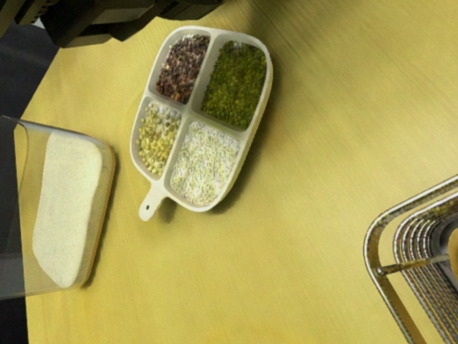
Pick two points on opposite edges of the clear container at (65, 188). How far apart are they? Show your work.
Actual size ≈ 19.7 cm
Edge pixels: (20, 297), (58, 127)
Size in pixels = √((58 - 20)² + (297 - 127)²) = 174 px
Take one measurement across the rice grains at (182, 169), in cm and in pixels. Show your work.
Actual size ≈ 3.6 cm
Edge pixels: (173, 190), (188, 157)
Size in pixels = √((188 - 173)² + (190 - 157)²) = 36 px
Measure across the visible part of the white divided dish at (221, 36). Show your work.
Actual size ≈ 16.5 cm
Edge pixels: (171, 198), (228, 30)
Size in pixels = √((228 - 171)² + (198 - 30)²) = 177 px
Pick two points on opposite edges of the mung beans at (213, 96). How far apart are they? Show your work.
Actual size ≈ 3.3 cm
Edge pixels: (207, 114), (219, 80)
Size in pixels = √((219 - 207)² + (114 - 80)²) = 36 px
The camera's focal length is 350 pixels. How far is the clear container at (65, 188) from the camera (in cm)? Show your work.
Depth = focal length × actual size / size in pixels = 350 × 19.7 / 174 = 39.6 cm
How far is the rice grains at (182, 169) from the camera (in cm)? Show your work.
Depth = focal length × actual size / size in pixels = 350 × 3.6 / 36 = 35.0 cm
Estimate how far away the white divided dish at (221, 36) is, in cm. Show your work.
Depth = focal length × actual size / size in pixels = 350 × 16.5 / 177 = 32.6 cm
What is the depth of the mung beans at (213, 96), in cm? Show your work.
Depth = focal length × actual size / size in pixels = 350 × 3.3 / 36 = 32.1 cm
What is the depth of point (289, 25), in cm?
29.1
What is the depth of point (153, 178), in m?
0.365
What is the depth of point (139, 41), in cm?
46.3
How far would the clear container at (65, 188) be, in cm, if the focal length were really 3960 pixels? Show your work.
Depth = focal length × actual size / size in pixels = 3960 × 19.7 / 174 = 448.3 cm
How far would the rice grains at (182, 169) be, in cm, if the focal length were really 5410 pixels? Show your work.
Depth = focal length × actual size / size in pixels = 5410 × 3.6 / 36 = 541.0 cm
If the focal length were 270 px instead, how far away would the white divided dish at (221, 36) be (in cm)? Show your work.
Depth = focal length × actual size / size in pixels = 270 × 16.5 / 177 = 25.2 cm
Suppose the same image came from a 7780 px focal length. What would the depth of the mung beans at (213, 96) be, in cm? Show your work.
Depth = focal length × actual size / size in pixels = 7780 × 3.3 / 36 = 713.2 cm
